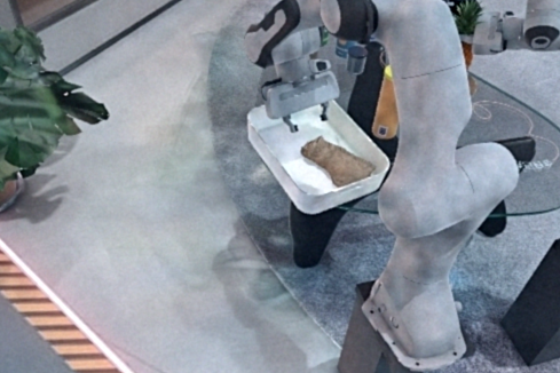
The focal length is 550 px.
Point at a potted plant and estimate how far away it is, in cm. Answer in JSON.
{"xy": [28, 104], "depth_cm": 109.5}
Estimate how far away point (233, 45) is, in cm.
251.0
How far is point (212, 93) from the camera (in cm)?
224.8
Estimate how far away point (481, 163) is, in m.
0.866
